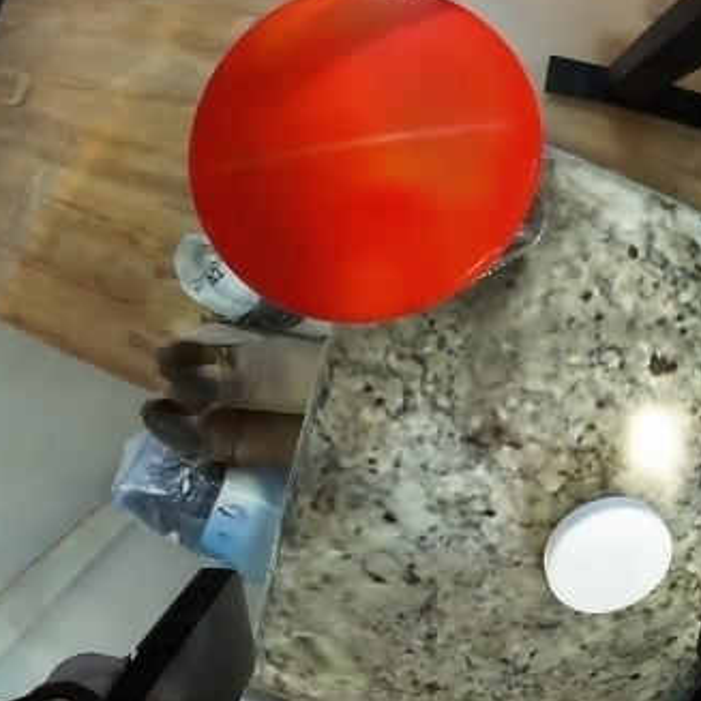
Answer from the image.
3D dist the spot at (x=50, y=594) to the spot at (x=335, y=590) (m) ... 0.558
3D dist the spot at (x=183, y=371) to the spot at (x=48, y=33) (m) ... 1.196
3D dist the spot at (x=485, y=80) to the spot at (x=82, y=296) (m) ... 1.368
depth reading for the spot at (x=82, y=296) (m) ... 1.240
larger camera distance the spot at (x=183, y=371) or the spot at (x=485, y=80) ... spot at (x=183, y=371)
